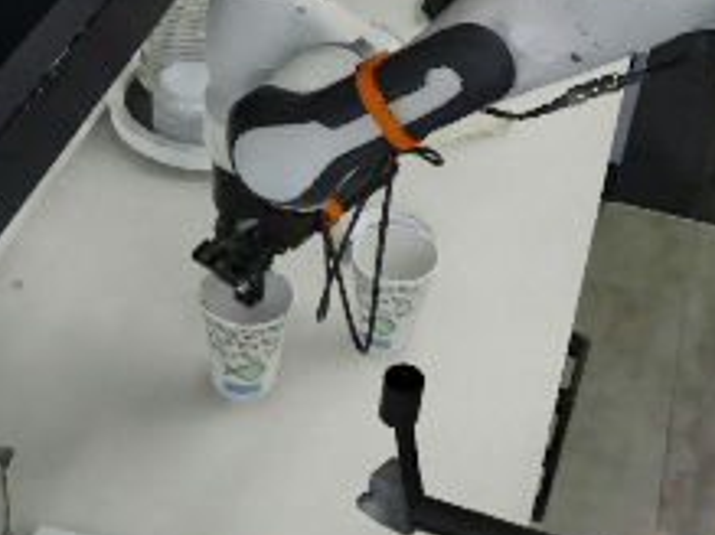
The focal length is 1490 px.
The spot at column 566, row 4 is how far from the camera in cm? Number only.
98
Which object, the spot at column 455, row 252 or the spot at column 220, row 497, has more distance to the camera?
spot at column 455, row 252
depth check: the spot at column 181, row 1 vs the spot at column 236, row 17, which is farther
spot at column 181, row 1
